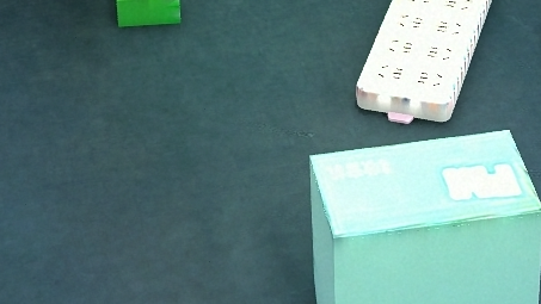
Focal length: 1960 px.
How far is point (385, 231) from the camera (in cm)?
151.8
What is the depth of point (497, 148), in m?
1.598
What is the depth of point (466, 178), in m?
1.568
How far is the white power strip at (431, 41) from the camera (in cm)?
204.3
